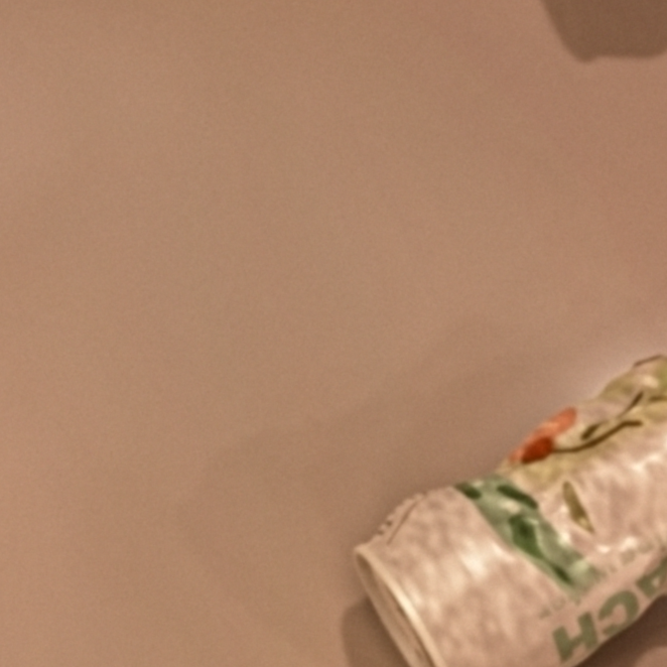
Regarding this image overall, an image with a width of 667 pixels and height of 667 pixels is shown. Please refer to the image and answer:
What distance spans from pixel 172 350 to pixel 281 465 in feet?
0.166

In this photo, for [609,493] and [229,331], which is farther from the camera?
[229,331]

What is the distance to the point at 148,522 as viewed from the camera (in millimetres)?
709

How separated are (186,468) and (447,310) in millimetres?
94

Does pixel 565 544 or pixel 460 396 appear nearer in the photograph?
pixel 565 544

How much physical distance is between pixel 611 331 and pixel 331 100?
118mm

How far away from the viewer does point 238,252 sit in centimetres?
74.1

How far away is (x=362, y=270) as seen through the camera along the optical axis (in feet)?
2.418

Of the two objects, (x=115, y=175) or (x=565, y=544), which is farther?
(x=115, y=175)

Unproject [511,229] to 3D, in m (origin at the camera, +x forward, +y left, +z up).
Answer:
(0.740, -0.055, 0.032)

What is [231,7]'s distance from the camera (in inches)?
30.43

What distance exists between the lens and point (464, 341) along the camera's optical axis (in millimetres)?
727

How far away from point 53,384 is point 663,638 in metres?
0.199

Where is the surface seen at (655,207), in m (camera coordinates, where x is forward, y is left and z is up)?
(0.741, -0.100, 0.039)

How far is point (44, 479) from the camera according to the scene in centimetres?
71.6

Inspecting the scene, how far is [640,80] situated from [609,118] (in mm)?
17

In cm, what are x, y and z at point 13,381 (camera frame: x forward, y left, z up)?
(72.8, 9.8, -1.5)

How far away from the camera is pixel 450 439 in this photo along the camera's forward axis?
28.17 inches

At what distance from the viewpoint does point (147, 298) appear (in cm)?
73.6

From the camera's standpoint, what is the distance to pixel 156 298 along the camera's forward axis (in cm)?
73.6

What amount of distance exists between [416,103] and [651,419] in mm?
153
